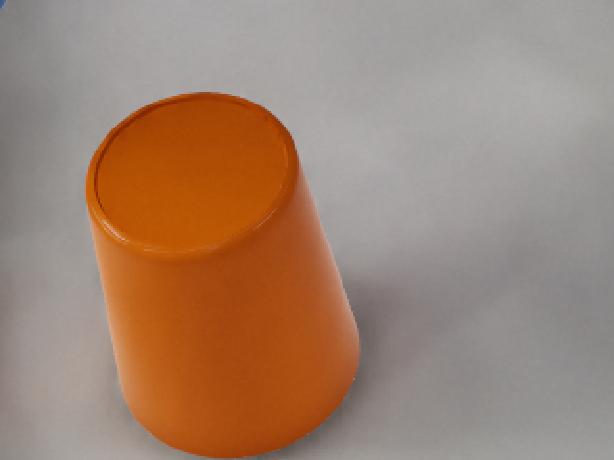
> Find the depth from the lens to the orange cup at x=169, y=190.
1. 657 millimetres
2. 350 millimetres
1.
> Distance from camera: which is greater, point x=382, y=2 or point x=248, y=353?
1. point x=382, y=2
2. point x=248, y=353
1.
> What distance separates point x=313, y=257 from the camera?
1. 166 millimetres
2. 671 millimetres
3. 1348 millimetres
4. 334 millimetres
2.
